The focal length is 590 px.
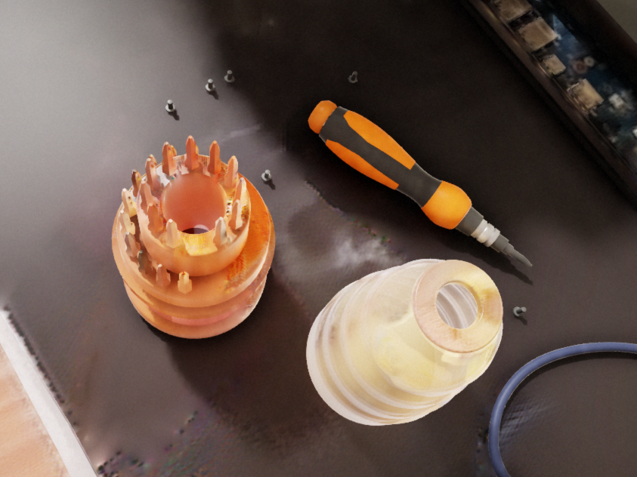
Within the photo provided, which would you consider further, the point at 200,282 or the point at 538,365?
the point at 538,365

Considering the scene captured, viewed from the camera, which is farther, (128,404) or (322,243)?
(322,243)

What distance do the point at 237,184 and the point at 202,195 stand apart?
29 mm

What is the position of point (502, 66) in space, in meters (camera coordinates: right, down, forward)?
(0.089, -0.083, 0.285)

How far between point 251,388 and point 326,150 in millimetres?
105

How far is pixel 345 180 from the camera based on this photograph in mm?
250

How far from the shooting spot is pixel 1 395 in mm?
202

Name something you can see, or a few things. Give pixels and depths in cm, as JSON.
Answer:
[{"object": "translucent ribbed container", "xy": [431, 318], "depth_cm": 14.8}, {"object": "orange screwdriver bit holder", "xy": [181, 275], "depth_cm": 16.0}]

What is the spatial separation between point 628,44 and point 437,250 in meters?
0.126

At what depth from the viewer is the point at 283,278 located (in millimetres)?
231

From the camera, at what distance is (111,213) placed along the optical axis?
22.7 centimetres

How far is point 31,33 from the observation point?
0.246m

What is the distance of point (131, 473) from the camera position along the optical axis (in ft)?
0.651

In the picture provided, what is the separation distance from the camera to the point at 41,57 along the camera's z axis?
24.4cm

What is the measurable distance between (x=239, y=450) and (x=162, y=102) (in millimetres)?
144

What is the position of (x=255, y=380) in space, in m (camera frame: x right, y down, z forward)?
(-0.024, 0.053, 0.216)

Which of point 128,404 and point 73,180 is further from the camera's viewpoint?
point 73,180

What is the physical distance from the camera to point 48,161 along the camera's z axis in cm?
22.9
